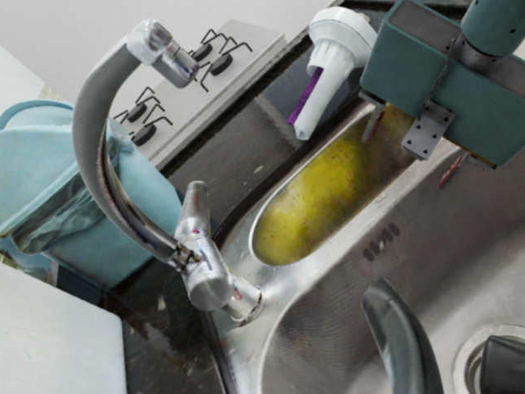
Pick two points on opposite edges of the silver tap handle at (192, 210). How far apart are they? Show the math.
True size ~ 6.7 cm
Opposite edges: (192, 181), (192, 236)
Apparent size = 236 - 181 = 55 px
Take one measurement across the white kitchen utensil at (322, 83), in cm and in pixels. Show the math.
True size ~ 20.0 cm
Opposite edges: (301, 139), (351, 9)
Apparent size = sqrt((351 - 301)**2 + (139 - 9)**2) = 139 px
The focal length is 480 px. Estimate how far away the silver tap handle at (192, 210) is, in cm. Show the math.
Distance = focal length * true size / apparent size = 480 * 6.7 / 55 = 58.5 cm
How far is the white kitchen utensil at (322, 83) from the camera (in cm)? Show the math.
Distance = focal length * true size / apparent size = 480 * 20.0 / 139 = 69.1 cm
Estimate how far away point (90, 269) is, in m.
0.745
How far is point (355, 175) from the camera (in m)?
0.766
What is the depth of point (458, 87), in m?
0.390
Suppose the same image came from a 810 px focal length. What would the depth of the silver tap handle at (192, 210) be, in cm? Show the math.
Distance = focal length * true size / apparent size = 810 * 6.7 / 55 = 98.7 cm
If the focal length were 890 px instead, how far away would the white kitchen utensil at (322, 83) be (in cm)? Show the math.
Distance = focal length * true size / apparent size = 890 * 20.0 / 139 = 128.1 cm
